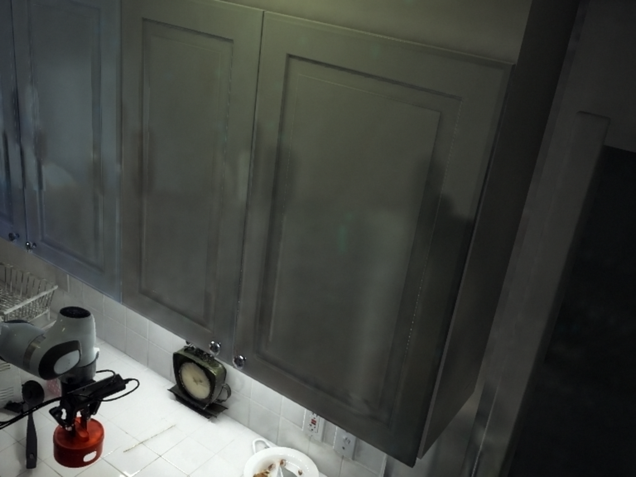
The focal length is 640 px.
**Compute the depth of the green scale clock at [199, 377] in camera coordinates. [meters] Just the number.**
1.96

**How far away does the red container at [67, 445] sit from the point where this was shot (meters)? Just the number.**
1.58

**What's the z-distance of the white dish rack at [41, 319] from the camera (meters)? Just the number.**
2.36

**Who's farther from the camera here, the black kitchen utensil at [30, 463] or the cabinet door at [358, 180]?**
black kitchen utensil

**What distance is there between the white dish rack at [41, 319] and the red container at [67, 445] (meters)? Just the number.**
0.90

